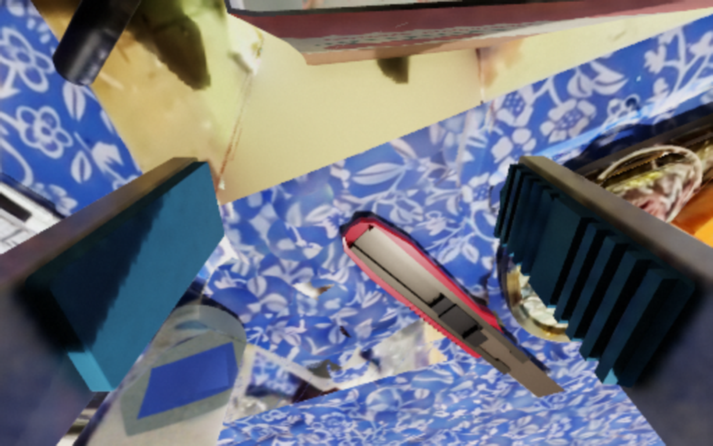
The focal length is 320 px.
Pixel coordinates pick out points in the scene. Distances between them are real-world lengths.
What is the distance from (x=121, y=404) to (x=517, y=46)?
232mm

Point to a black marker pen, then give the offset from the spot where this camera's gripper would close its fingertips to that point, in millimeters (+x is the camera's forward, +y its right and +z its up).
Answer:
(88,34), offset (36, -100, 64)

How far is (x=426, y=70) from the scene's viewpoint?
0.141 meters

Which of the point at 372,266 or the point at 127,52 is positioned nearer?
the point at 127,52

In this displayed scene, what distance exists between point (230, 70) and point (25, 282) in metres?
0.124

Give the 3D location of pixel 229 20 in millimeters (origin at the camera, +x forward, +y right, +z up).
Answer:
(129, -51, 82)

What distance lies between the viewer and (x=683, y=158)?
163 millimetres

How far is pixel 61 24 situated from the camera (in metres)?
0.126

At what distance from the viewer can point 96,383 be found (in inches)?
1.83

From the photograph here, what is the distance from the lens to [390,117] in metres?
0.150

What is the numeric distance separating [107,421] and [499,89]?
0.223 metres

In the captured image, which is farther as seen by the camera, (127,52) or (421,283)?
(421,283)

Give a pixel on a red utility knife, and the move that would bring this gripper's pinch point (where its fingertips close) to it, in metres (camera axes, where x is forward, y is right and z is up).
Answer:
(386, 257), offset (0.100, 0.017, -0.026)

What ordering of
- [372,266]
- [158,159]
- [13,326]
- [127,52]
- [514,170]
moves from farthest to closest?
[372,266]
[158,159]
[127,52]
[514,170]
[13,326]

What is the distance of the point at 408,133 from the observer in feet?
0.505

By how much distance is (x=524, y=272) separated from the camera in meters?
0.071

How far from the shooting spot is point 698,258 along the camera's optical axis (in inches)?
1.57

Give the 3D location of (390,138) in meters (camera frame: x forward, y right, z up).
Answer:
(0.155, 0.017, 0.041)

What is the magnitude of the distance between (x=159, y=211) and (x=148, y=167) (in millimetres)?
118
